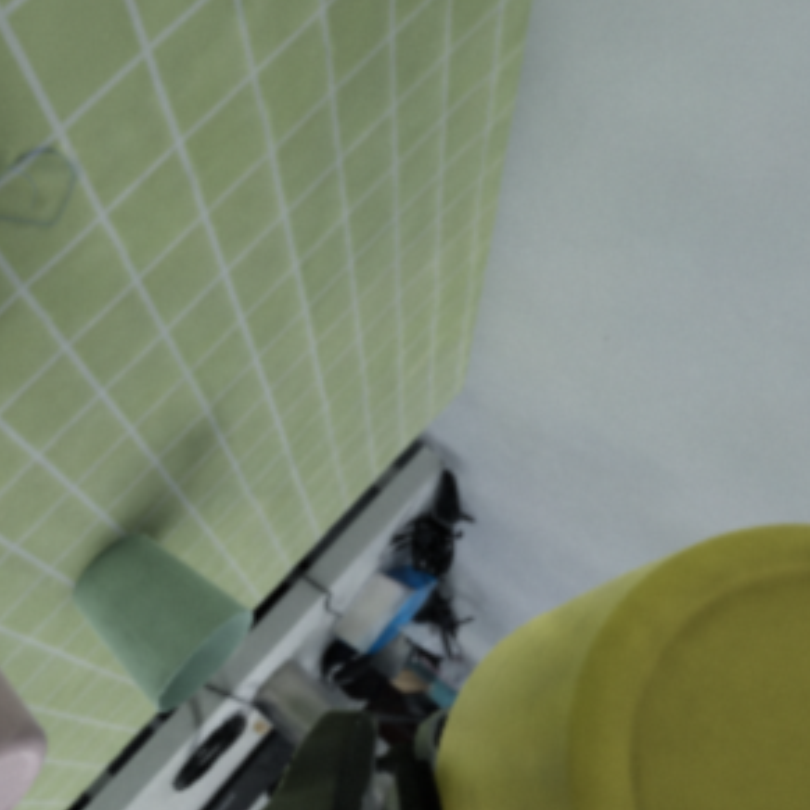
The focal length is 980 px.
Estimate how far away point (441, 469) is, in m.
1.201
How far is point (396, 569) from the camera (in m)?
1.404
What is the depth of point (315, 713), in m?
1.189
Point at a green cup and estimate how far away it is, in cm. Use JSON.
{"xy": [157, 652], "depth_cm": 52.2}
